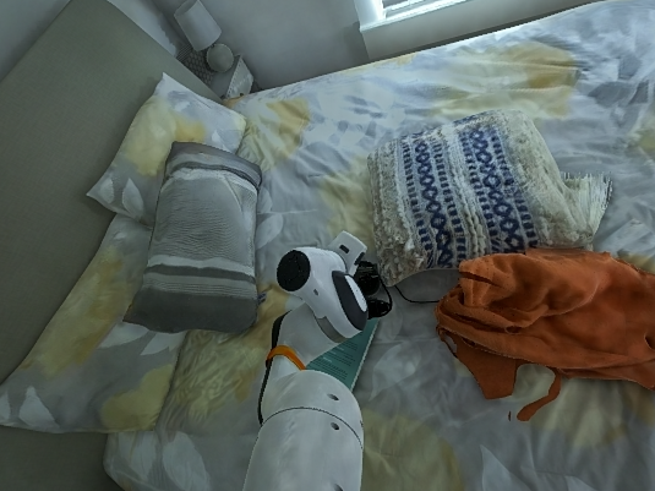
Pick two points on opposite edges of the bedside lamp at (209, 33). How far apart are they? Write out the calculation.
True size ≈ 16.1 cm
Edges: (192, 45), (219, 27)
Size in the image = sqrt((219 - 192)^2 + (45 - 27)^2) = 32 px
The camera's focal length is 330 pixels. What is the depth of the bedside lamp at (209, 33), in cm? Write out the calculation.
Depth = focal length * true size / size in the image = 330 * 16.1 / 32 = 166.0 cm
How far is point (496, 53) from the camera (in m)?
1.148
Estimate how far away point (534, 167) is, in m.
0.804
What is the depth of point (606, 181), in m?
0.807
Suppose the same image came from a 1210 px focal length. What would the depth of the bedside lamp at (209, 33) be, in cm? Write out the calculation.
Depth = focal length * true size / size in the image = 1210 * 16.1 / 32 = 608.8 cm
